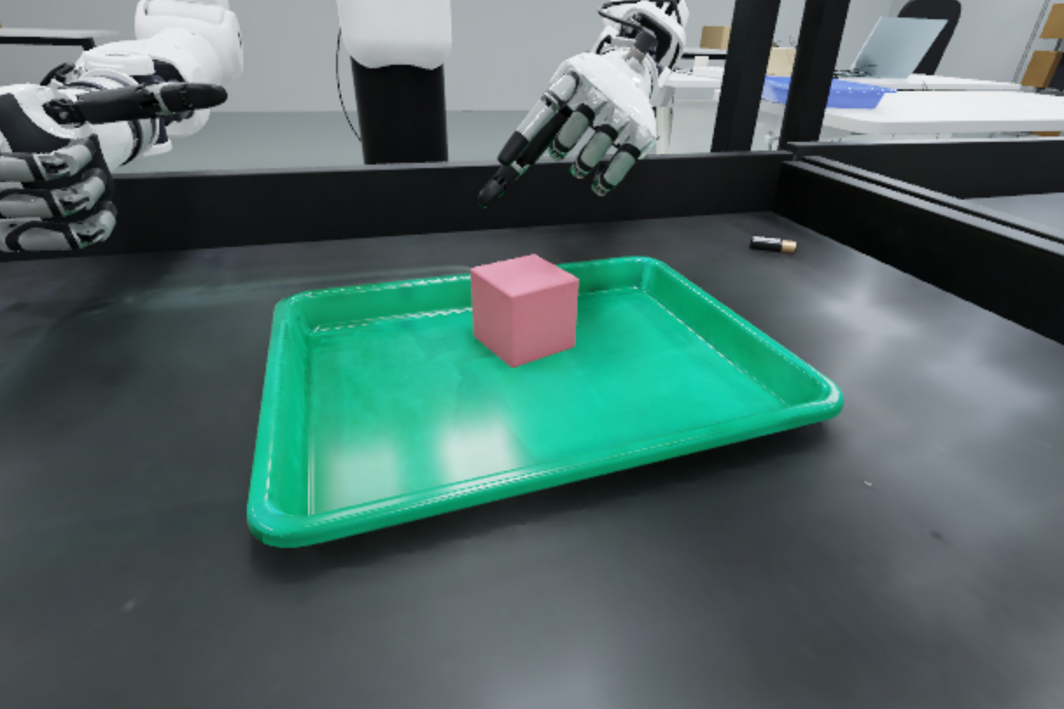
object width the pink block near (531, 314) (inches) = 3
distance from camera to the pink block near (531, 314) (inches) = 15
distance camera to the green tray near (457, 429) (inches) = 13
